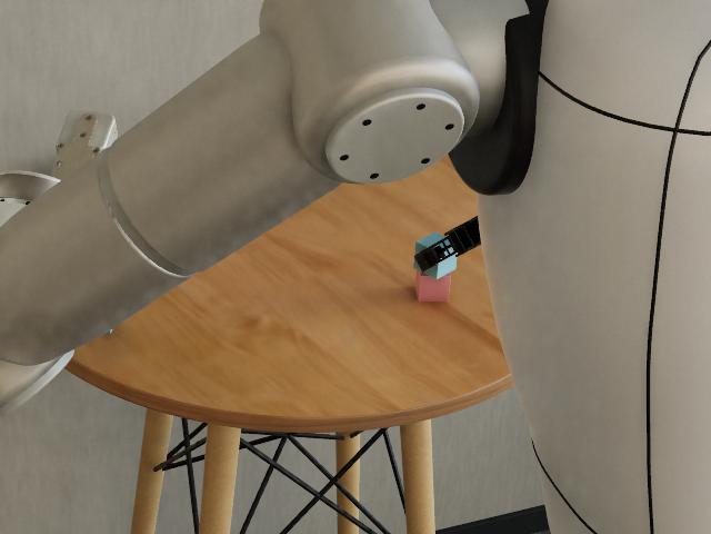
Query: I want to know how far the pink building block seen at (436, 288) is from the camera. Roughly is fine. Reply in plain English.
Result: That's 155 cm.
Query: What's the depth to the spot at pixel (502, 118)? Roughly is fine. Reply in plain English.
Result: 79 cm.
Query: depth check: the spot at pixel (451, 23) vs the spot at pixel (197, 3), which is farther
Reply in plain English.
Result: Farther: the spot at pixel (197, 3)
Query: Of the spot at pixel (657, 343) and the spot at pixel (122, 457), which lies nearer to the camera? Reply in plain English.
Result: The spot at pixel (657, 343) is the nearer one.
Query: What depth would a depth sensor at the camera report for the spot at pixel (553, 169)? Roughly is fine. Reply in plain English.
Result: The depth is 78 cm.
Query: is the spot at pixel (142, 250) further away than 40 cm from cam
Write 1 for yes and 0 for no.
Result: 1
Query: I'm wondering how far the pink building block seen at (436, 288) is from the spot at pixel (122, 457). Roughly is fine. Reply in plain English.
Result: I'd say 68 cm.
